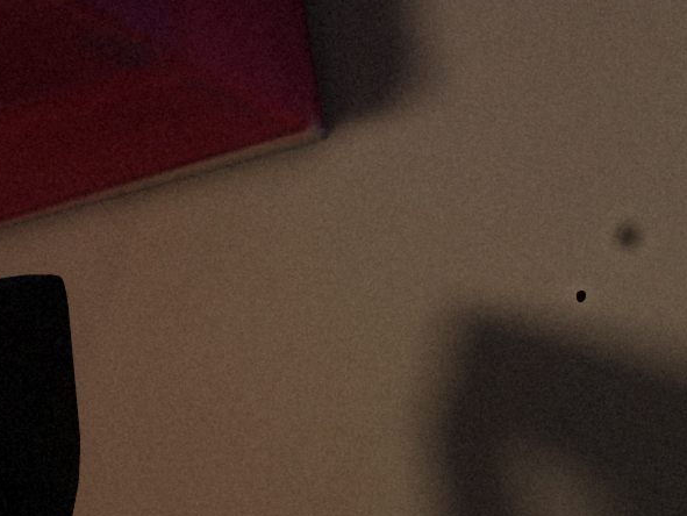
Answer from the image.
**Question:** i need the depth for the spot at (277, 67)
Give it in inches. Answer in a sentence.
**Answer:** The spot at (277, 67) is at a depth of 5.8 inches.

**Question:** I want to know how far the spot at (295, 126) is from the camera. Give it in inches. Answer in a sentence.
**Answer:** The distance between the lens and the spot at (295, 126) is 5.9 inches.

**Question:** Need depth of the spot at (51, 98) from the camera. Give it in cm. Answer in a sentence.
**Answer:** Seen from the camera, the spot at (51, 98) lies at a depth of 12.7 centimeters.

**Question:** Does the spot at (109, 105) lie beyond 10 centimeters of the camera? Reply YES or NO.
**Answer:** YES

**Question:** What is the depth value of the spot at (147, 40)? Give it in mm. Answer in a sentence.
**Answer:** Measured from the camera, the spot at (147, 40) is 112 millimeters away.

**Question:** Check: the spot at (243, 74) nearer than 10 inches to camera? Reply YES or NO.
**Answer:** YES

